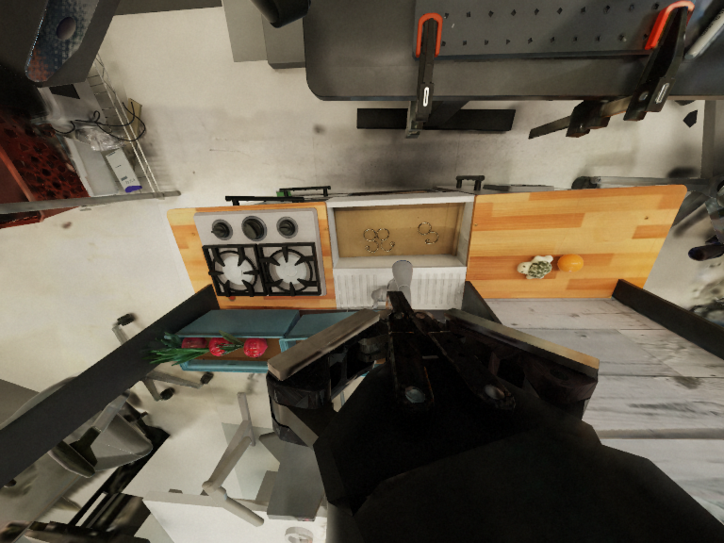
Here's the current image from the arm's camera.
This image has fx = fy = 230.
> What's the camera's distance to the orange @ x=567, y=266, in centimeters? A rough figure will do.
Approx. 48 centimeters.
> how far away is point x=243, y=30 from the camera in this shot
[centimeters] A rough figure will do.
Approx. 85 centimeters.
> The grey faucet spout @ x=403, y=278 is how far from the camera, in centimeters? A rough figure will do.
Approx. 38 centimeters.
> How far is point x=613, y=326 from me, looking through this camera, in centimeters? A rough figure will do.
Approx. 45 centimeters.
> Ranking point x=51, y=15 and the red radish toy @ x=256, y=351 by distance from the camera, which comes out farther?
The red radish toy @ x=256, y=351.
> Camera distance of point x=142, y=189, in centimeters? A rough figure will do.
Approx. 113 centimeters.
